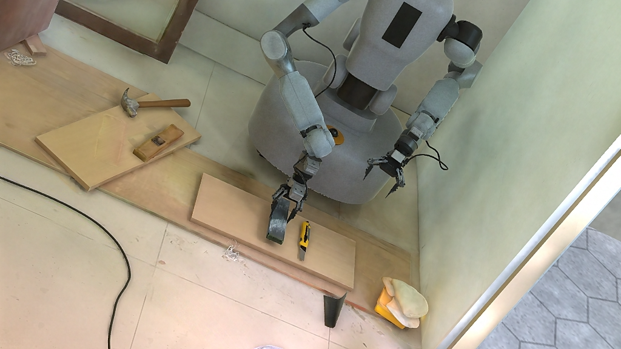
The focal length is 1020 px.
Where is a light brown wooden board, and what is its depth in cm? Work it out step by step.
Location: (246, 228)
Edges: (195, 196), (354, 266)
Size in pixels = √((354 − 195)² + (266 − 196)²) = 174 px
True size ≈ 59.8 cm
Depth = focal length × true size / size in pixels = 1020 × 59.8 / 174 = 350.6 cm
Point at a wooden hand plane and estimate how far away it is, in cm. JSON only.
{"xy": [170, 137], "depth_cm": 351.1}
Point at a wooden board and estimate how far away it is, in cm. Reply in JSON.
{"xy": [88, 155], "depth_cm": 327.4}
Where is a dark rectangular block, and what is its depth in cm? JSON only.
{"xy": [277, 232], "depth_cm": 337.0}
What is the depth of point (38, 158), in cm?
318.0
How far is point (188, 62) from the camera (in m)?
4.020
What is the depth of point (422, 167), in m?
4.199
